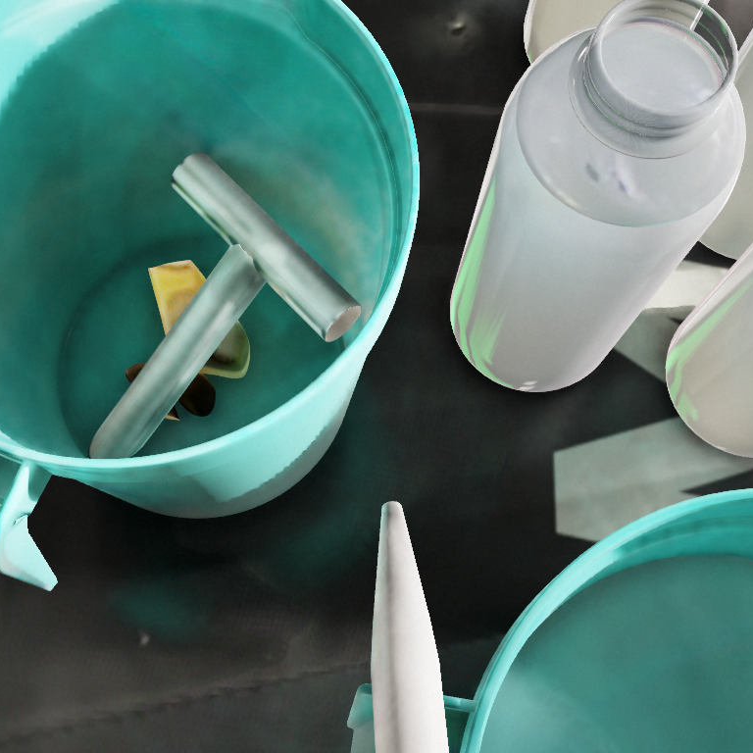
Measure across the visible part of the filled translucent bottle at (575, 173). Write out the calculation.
Real size ≈ 6.6 cm
Edge pixels: (502, 115), (682, 258)
Size in the image = √((682 − 502)² + (258 − 115)²) = 230 px
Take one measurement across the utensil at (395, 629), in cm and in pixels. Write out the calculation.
Real size ≈ 1.1 cm
Edge pixels: (372, 632), (431, 625)
Size in the image = √((431 − 372)² + (632 − 625)²) = 59 px
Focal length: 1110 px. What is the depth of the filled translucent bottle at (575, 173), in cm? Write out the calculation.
Depth = focal length × real size ÷ size in the image = 1110 × 6.6 ÷ 230 = 31.9 cm
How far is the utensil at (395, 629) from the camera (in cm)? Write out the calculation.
Depth = focal length × real size ÷ size in the image = 1110 × 1.1 ÷ 59 = 20.7 cm
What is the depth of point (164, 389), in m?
0.416
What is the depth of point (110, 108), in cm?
37.7
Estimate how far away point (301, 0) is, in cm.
31.9
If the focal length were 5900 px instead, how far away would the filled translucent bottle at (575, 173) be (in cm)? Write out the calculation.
Depth = focal length × real size ÷ size in the image = 5900 × 6.6 ÷ 230 = 169.3 cm
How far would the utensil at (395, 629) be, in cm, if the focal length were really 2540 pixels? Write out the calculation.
Depth = focal length × real size ÷ size in the image = 2540 × 1.1 ÷ 59 = 47.4 cm
